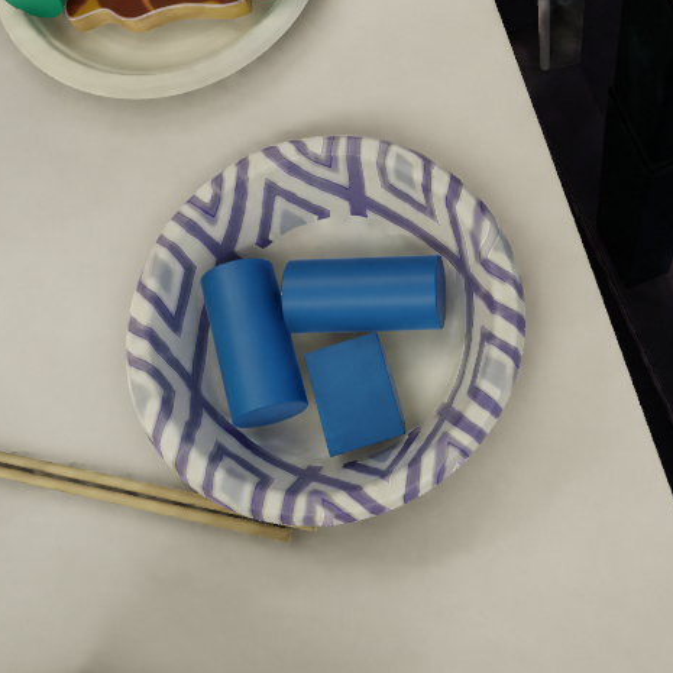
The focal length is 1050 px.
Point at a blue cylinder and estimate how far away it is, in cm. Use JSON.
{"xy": [363, 284], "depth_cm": 39.8}
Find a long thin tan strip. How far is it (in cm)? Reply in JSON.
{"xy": [136, 488], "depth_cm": 40.8}
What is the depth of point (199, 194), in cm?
40.8
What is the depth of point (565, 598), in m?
0.392
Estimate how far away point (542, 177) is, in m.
0.443
